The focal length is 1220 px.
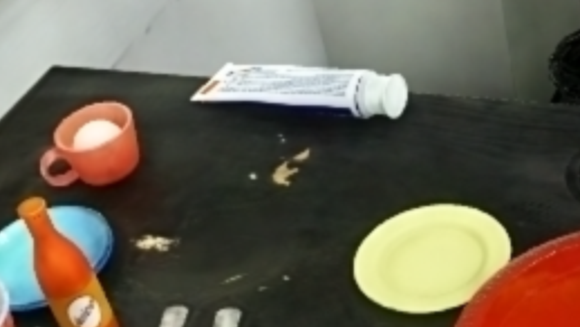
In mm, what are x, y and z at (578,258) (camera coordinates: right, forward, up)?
(154, 650, -51)

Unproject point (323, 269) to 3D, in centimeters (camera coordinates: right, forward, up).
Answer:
(2.1, 76.3, -6.7)

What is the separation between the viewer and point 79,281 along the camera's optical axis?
28.28 inches

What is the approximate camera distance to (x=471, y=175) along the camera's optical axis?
80.2 cm

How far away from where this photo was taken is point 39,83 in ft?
3.418

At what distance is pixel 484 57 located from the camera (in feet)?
6.375

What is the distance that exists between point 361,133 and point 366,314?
18.6 cm

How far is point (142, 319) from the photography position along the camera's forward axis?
2.516ft

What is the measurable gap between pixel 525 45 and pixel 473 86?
103 mm

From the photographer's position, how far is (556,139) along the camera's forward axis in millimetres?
811

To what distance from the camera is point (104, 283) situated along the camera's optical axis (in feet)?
2.641

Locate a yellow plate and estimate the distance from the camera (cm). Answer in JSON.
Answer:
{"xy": [440, 276], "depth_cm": 72.9}

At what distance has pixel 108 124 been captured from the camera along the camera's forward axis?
88.5cm

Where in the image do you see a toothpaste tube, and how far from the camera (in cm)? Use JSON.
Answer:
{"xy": [294, 86], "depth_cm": 89.4}
